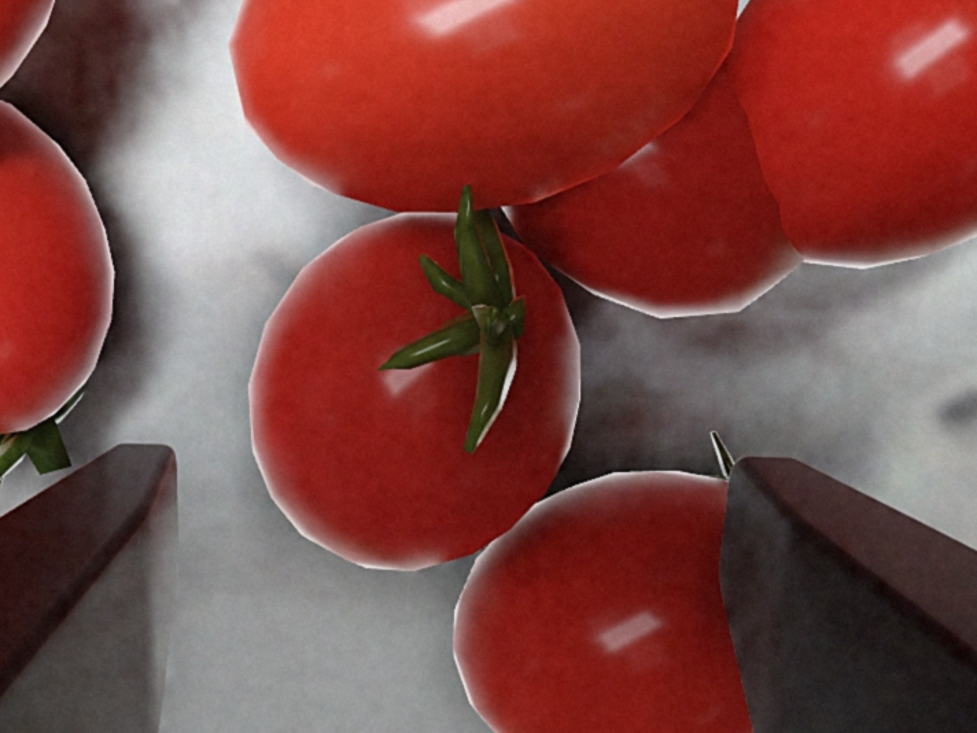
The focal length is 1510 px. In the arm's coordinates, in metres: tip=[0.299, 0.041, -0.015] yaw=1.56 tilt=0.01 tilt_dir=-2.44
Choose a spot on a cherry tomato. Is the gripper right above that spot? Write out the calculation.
Cherry tomato: pixel (439, 363)
Going straight down, the gripper lands at: (445, 492)
Offset right in the image ≈ -0.001 m
Offset up in the image ≈ 0.010 m
Image right, in the arm's axes = (cos(yaw), sin(yaw)) = (cos(1.56), sin(1.56)) = (0.011, 1.000)
Image up, in the arm's axes = (-sin(yaw), cos(yaw)) = (-1.000, 0.011)
Move = offset right * image right + offset up * image up = -0.001 * (0.011, 1.000) + 0.010 * (-1.000, 0.011) = (-0.010, -0.001) m
Target = tip + move = (0.299, 0.041) + (-0.010, -0.001) = (0.289, 0.040) m
Length of the move = sqrt((-0.010)^2 + (-0.001)^2) = 0.010 m
Lined up (within 0.02 m)? 0.010 < 0.02, so yes
